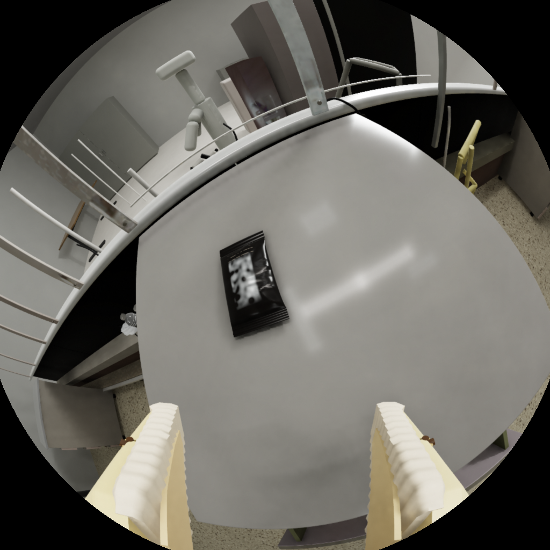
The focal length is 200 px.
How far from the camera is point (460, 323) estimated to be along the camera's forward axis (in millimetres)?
143

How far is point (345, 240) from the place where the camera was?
224 mm

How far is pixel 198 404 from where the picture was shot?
20.5cm

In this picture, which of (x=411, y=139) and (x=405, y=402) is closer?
(x=405, y=402)

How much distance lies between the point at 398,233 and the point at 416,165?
14.5 cm

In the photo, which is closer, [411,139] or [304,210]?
[304,210]

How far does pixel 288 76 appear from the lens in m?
0.821

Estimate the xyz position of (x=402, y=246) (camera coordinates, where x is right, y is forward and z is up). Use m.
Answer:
(0.144, 0.197, 0.032)

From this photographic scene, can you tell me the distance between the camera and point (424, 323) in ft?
0.523

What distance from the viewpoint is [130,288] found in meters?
0.677

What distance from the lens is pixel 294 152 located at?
0.322 metres

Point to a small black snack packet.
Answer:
(251, 308)

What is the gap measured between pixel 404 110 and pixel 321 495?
0.930 metres

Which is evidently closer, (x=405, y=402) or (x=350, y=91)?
(x=405, y=402)

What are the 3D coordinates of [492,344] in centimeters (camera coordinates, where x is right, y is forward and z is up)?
(23.1, 11.6, -7.4)

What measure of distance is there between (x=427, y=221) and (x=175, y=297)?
14.29 inches

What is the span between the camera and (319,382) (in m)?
0.175

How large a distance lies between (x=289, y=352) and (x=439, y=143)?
1.084 metres
